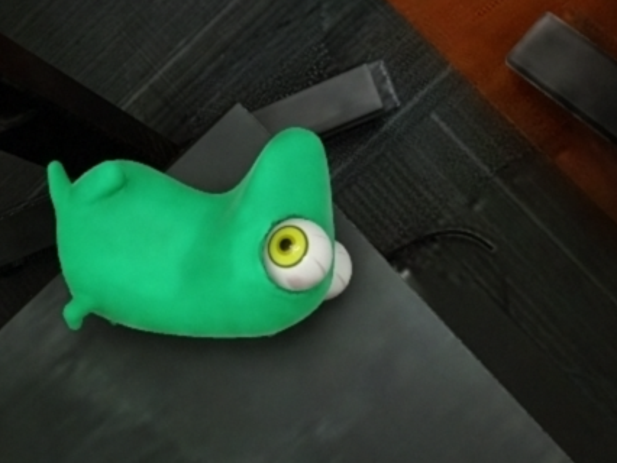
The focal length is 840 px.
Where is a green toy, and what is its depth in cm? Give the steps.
Location: (178, 248)
Opposite edges: (61, 262), (332, 224)
Size in pixels = √((332 - 61)² + (262 - 224)²) = 274 px
Physical size ≈ 11.3 cm
Depth = focal length × physical size / size in pixels = 840 × 11.3 / 274 = 34.6 cm
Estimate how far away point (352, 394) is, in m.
0.37
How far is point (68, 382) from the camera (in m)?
0.40
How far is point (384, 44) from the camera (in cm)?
113.5
